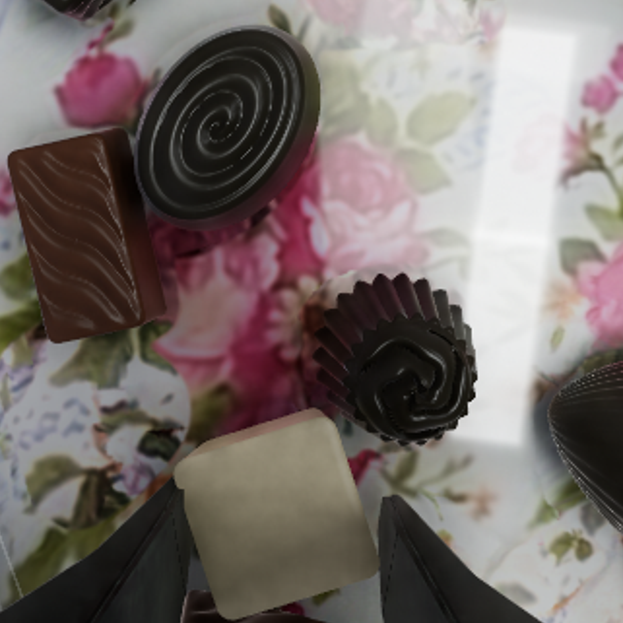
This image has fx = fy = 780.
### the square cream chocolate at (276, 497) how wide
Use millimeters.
28

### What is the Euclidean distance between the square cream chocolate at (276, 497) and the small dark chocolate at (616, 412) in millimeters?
55

